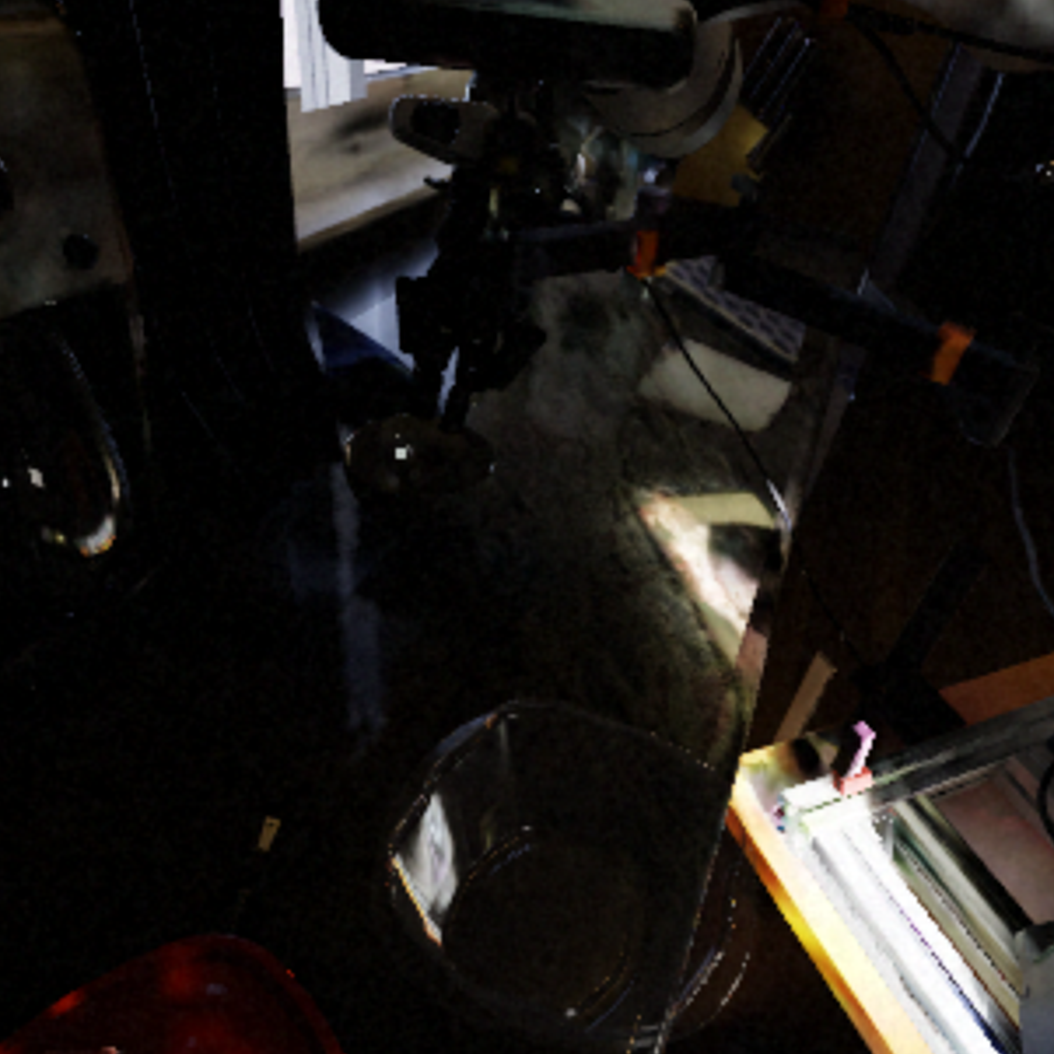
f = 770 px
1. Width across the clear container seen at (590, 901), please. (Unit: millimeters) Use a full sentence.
In reality, the clear container seen at (590, 901) is 174 mm wide.
